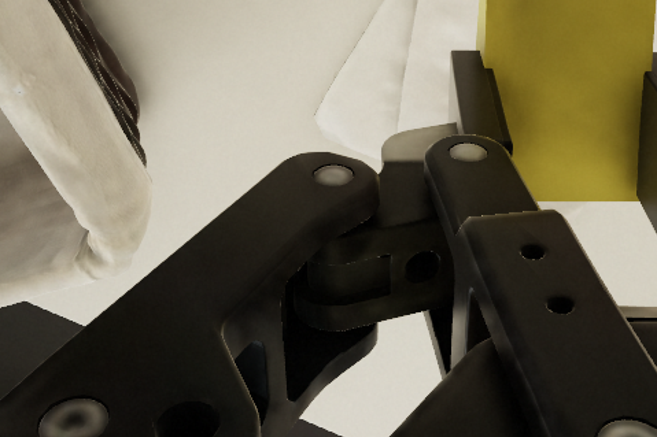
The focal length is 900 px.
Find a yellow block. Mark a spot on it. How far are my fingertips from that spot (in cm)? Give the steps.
Where the fingertips would meet: at (551, 103), depth ≈ 16.9 cm
Yellow block: at (568, 115), depth ≈ 15.6 cm
Ahead = object depth - fingertip depth = 15.6 - 16.9 = -1.3 cm
Right of the fingertips ≈ 0.1 cm
Down from the fingertips ≈ 0.3 cm
Straight-line distance = √(ahead² + right² + down²) = √((-1.3)² + 0.1² + 0.3²) = 1.3 cm
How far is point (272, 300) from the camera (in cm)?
10.1
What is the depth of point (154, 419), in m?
0.079
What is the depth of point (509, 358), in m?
0.083
